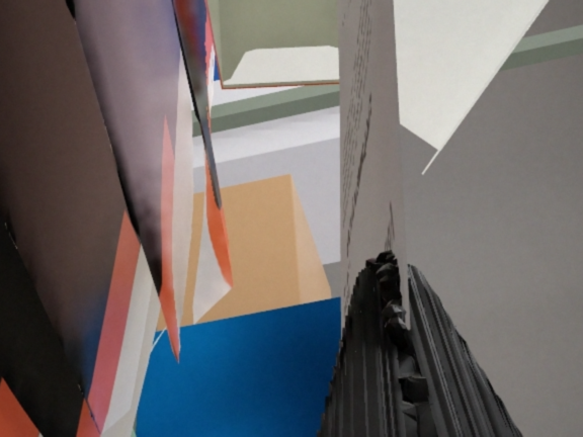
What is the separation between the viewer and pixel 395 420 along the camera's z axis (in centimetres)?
7.0

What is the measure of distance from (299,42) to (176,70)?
8.1 cm

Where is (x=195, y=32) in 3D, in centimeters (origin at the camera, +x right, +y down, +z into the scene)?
(-2.6, -5.1, 23.4)

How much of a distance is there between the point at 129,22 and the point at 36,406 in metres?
0.108

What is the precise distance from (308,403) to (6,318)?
92.6 centimetres

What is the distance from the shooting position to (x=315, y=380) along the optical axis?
1.132m

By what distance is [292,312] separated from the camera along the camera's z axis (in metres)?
1.214

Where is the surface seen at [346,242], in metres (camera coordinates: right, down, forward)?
(0.012, 0.005, 0.183)

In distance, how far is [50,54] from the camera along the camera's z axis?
0.224m

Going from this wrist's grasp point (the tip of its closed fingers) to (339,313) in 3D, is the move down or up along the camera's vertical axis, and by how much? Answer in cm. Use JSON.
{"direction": "down", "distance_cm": 12.5}

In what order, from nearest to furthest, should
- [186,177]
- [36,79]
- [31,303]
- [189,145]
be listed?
[36,79] < [31,303] < [186,177] < [189,145]

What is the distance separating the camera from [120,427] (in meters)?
0.312

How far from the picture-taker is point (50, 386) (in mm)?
244

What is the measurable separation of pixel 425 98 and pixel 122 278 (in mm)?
121

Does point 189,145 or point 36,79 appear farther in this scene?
point 189,145

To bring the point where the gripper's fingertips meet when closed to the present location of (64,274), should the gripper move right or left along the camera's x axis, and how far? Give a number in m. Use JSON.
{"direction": "left", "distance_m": 0.071}

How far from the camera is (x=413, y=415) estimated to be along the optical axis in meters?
0.070

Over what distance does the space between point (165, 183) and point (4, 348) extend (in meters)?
0.073

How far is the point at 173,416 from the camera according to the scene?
3.770 feet

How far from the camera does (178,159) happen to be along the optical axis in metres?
0.317

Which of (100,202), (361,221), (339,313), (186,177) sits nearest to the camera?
(361,221)

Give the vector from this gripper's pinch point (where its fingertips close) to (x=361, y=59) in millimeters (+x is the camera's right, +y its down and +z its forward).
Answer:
(1, -38, 49)

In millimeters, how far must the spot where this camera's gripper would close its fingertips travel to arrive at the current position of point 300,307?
1121

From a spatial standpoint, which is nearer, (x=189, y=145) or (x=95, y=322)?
(x=95, y=322)

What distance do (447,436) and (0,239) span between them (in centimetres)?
17.1

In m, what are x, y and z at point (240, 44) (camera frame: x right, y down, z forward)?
(-0.017, -0.057, 0.277)

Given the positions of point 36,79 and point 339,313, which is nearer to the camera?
point 36,79
